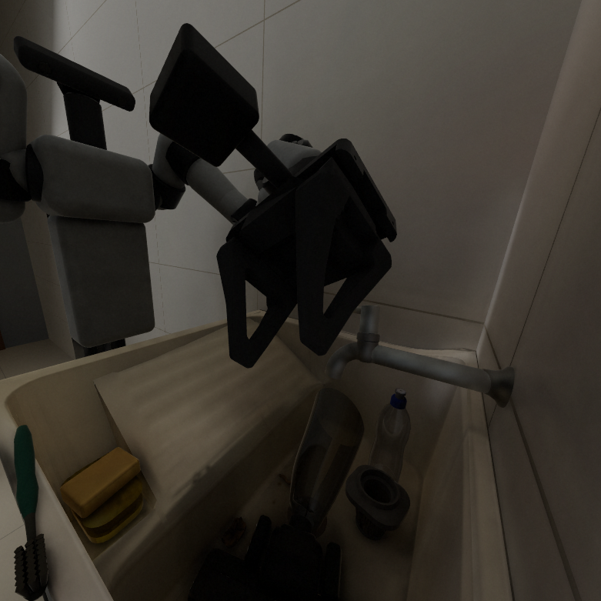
What's the z-distance of the grey vacuum filter seen at 363,486 from the camera? Measure in centimetres. Round it. Tell me briefly.
Answer:
That's 40 cm.
Tell me the distance between the camera and the green toothbrush seen at 32,577. Measure in centimetres. Round it. Tell me briefly.
Answer:
The green toothbrush seen at 32,577 sits about 12 cm away.
Which one's further back, the yellow scrubber seen at 129,502 or the smoky clear vacuum attachment seen at 336,433? Tell me briefly.
Answer:
The smoky clear vacuum attachment, by depth.
How far is the clear bottle seen at 394,425 from where the picture was taken? Measure in centimetres. Round it. Use a full sentence.
Answer:
The camera is 45 cm from the clear bottle seen at 394,425.
Say the depth of the black vacuum floor nozzle seen at 221,594. Measure in centimetres. Round it. Tell me briefly.
Answer:
It's about 29 cm away.
What's the length of the vector from the grey vacuum filter seen at 363,486 to the green toothbrush seen at 32,577? Measure in centimetres. Round it. Tell me briefly.
Answer:
They're about 41 cm apart.
What distance is the wall tap seen at 489,382 from the camera at? Measure in centimetres. Round it. Tell me briefly.
Answer:
About 24 cm.
Please report the distance between the lens and pixel 404,128. Measure in centimetres. Round it. Tell me briefly.
Answer:
Its depth is about 50 cm.
